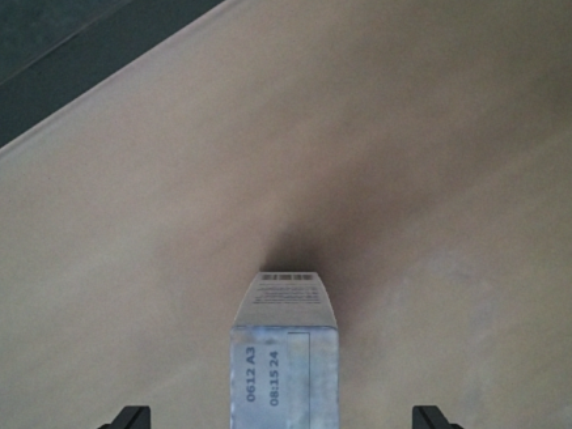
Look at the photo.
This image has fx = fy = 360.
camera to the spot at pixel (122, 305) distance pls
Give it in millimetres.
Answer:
231
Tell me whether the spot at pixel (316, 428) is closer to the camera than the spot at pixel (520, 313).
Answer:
yes
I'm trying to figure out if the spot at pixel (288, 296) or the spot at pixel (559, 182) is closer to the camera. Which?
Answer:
spot at pixel (288, 296)
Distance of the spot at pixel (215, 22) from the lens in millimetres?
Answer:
224
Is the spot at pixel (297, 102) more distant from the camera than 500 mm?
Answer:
no
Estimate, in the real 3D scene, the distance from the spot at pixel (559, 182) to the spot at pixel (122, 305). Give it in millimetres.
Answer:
286
